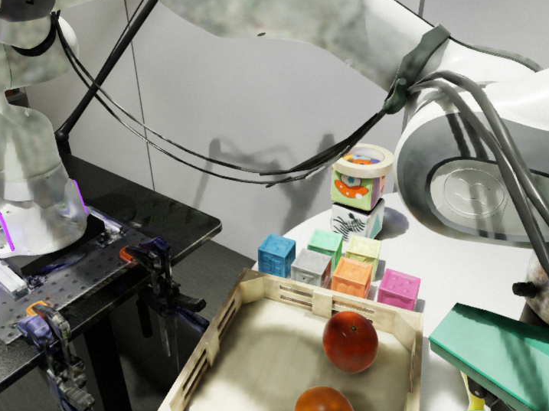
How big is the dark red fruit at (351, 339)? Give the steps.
Actual size ≈ 7.6 cm
Edges: (330, 361), (369, 321)
Size in the image = √((369 − 330)² + (361 − 321)²) = 56 px
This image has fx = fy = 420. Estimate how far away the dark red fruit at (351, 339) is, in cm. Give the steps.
Depth = focal length × actual size ÷ size in the image = 420 × 7.6 ÷ 56 = 57.0 cm
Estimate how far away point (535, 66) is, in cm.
31.7
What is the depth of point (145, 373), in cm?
144.2
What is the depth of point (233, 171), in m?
1.782
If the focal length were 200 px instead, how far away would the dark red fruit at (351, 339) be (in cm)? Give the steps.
Depth = focal length × actual size ÷ size in the image = 200 × 7.6 ÷ 56 = 27.1 cm
